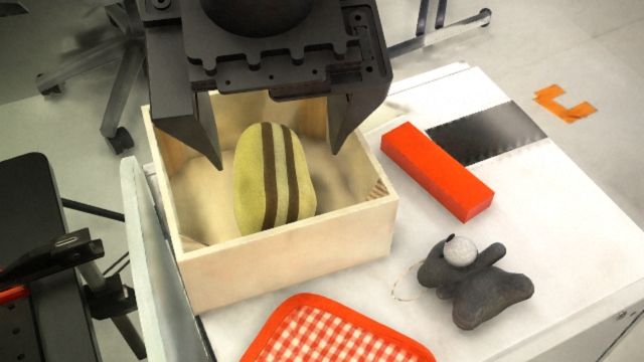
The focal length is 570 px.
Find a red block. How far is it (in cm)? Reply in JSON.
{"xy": [404, 145], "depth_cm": 42.9}
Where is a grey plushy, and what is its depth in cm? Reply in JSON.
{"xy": [471, 280], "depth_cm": 34.3}
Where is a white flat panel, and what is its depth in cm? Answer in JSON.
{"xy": [158, 296], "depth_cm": 33.1}
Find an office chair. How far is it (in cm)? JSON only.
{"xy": [120, 141], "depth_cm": 152.6}
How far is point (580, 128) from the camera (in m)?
1.63
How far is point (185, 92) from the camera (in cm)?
27.7
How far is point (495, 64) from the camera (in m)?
1.81
